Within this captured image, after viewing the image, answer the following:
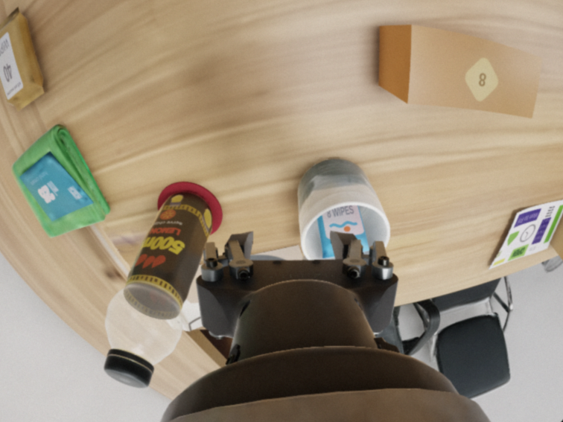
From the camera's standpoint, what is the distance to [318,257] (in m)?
0.289

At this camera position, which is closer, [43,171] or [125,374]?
[125,374]

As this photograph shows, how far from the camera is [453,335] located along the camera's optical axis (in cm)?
109.4

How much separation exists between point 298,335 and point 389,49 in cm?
25.0

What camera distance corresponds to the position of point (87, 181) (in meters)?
0.313

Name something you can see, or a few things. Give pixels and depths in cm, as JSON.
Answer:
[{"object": "office chair", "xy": [433, 326], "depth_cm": 81.7}, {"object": "flat blue rectangle", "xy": [46, 179], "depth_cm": 28.6}, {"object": "plastic bottle", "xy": [158, 303], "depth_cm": 20.3}, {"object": "orange box", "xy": [425, 54], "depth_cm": 16.8}, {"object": "green folded cloth", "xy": [75, 163], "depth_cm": 29.0}]

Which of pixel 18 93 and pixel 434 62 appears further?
pixel 18 93

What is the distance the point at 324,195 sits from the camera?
9.98 inches

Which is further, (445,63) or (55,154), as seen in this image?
(55,154)

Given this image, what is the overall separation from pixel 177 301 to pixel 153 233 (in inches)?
3.18

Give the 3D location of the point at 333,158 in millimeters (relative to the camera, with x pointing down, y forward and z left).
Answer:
(-59, 305, -59)

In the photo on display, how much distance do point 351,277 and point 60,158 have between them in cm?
36.6

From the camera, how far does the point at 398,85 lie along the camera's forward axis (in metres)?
0.206

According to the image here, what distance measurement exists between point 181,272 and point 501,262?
0.550m

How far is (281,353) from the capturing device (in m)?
0.042

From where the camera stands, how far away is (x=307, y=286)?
0.086m

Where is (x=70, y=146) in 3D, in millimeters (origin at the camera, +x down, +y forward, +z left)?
(-84, 283, 278)

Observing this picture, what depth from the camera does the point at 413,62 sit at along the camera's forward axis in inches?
6.82
